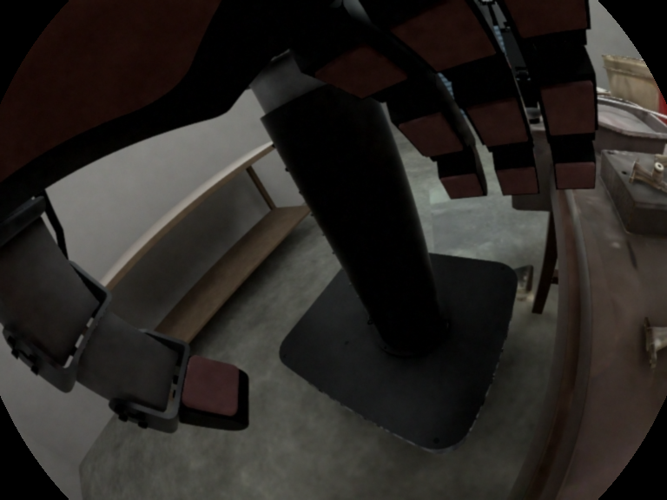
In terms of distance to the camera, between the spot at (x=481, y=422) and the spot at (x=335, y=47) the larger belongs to the spot at (x=481, y=422).
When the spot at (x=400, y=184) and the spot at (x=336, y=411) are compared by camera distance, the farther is the spot at (x=336, y=411).
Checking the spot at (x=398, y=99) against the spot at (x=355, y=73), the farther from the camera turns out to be the spot at (x=398, y=99).
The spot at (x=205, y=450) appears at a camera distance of 86.3 cm.
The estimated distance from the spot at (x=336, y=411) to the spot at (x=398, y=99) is 105.2 cm.
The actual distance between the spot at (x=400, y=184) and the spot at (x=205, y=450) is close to 143.7 cm.
